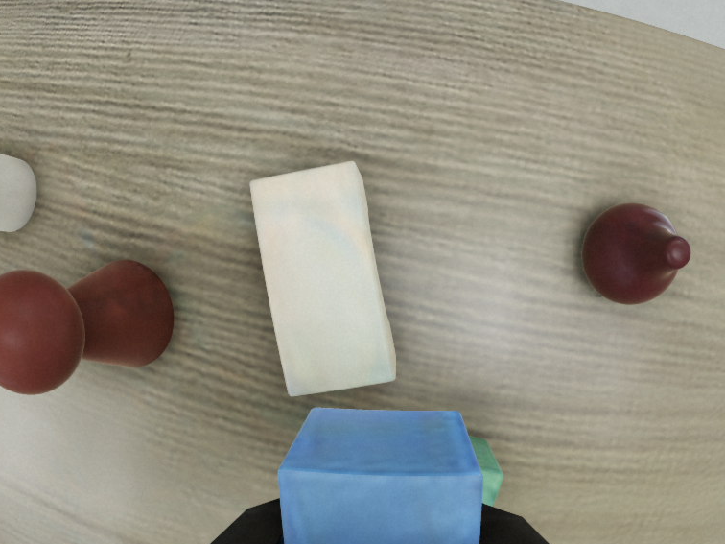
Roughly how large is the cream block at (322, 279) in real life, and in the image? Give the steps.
True size ≈ 6.0 cm
Edges: (302, 169), (343, 389)
Size in pixels = √((343 − 302)² + (389 − 169)²) = 224 px
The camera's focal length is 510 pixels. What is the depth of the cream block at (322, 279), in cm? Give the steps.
Distance from the camera = focal length × true size ÷ size in pixels = 510 × 6.0 ÷ 224 = 13.7 cm
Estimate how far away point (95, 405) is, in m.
0.154
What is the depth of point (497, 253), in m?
0.162
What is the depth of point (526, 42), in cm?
17.0
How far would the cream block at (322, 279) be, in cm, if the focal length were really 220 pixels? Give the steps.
Distance from the camera = focal length × true size ÷ size in pixels = 220 × 6.0 ÷ 224 = 5.9 cm
